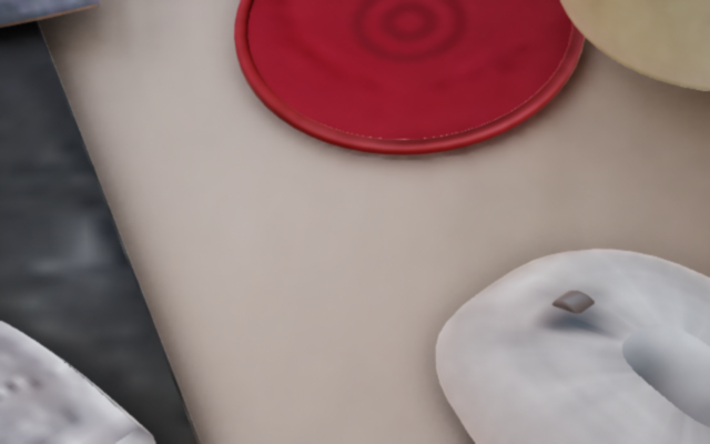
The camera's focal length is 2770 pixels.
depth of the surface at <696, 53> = 0.649 m
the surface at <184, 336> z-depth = 0.653 m
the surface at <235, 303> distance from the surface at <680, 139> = 0.119 m
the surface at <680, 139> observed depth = 0.687 m
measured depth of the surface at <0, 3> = 0.710 m
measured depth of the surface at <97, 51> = 0.720 m
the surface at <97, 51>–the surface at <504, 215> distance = 0.121 m
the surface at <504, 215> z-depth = 0.673 m
